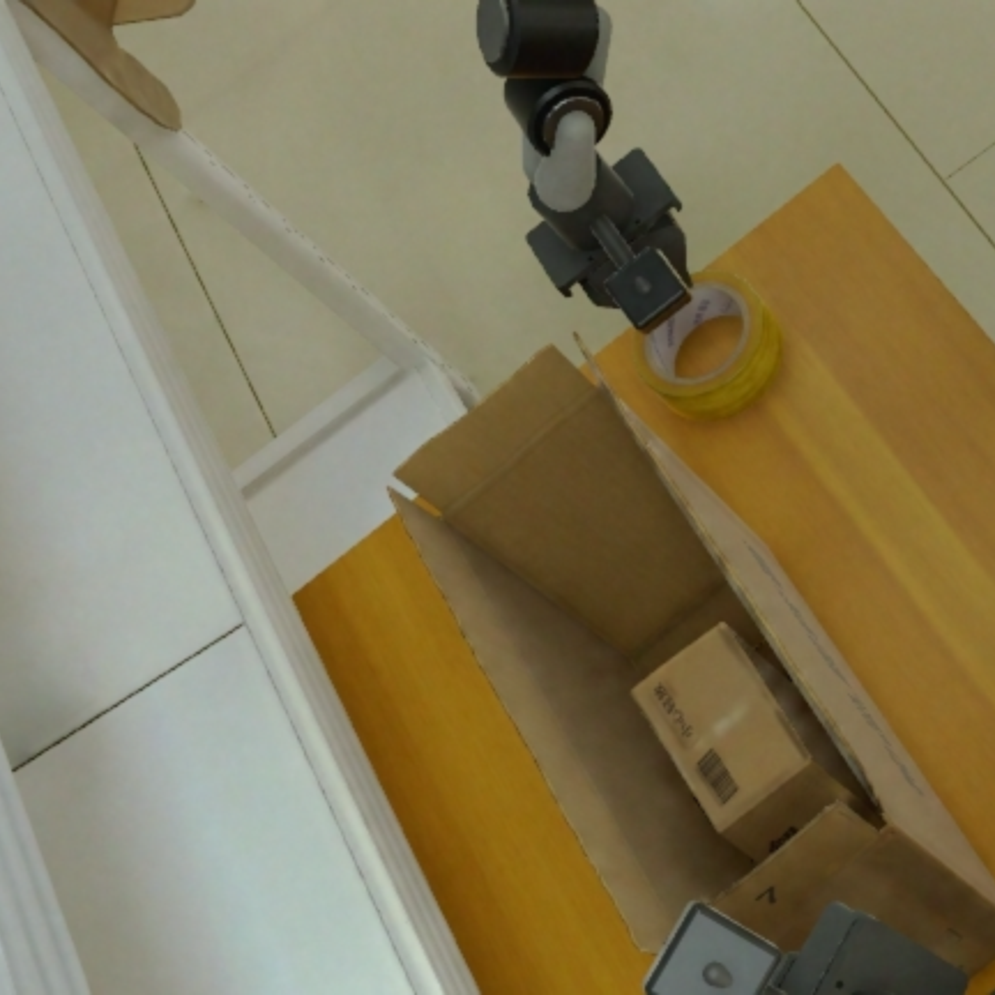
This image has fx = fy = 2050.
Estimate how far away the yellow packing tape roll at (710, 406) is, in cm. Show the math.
Real size ~ 10.5 cm
Opposite edges: (661, 400), (762, 299)
Size in the image = sqrt((762 - 661)**2 + (400 - 299)**2) = 143 px
Distance from the camera = focal length * real size / size in the image = 2050 * 10.5 / 143 = 150.5 cm
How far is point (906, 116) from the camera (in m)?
2.265
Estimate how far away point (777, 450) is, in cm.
149.7
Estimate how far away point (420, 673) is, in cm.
153.8
